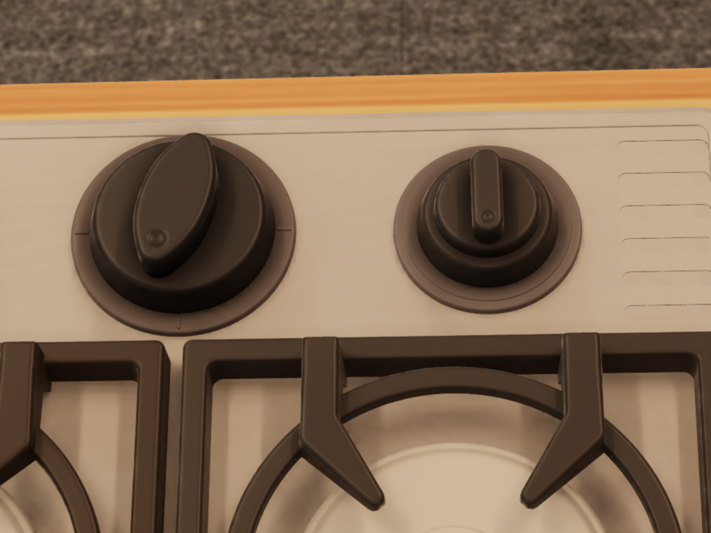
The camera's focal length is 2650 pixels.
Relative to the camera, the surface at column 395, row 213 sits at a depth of 68 cm.
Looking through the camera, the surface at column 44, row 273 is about 68 cm away.
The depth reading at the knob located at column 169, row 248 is 66 cm.
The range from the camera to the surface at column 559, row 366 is 66 cm.
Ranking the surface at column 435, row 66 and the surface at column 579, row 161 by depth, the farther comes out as the surface at column 435, row 66.
